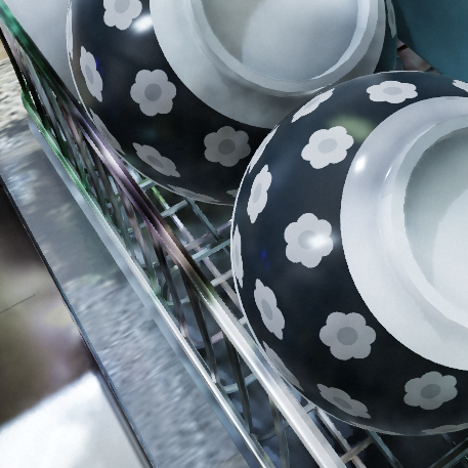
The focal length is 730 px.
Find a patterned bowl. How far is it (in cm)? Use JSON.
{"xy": [351, 206], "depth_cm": 22.1}
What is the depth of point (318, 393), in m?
0.24
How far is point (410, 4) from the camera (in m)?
0.41
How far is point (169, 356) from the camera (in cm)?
33.6
